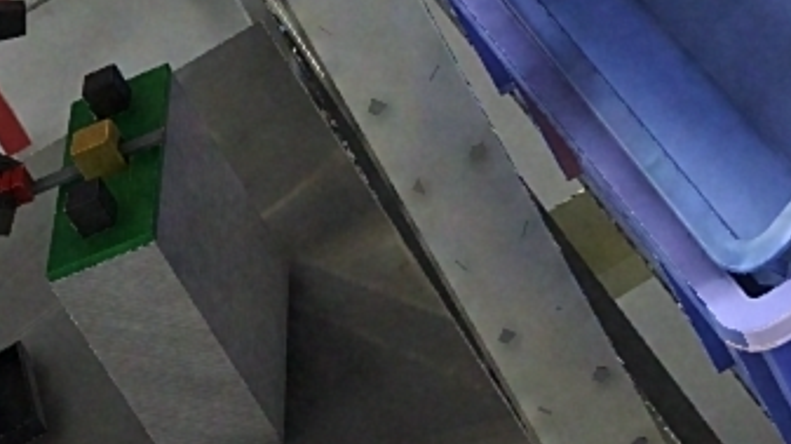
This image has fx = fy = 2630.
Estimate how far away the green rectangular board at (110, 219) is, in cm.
149.4
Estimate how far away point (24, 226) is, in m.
1.832
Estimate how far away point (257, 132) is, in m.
1.783
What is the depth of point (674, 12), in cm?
151.2
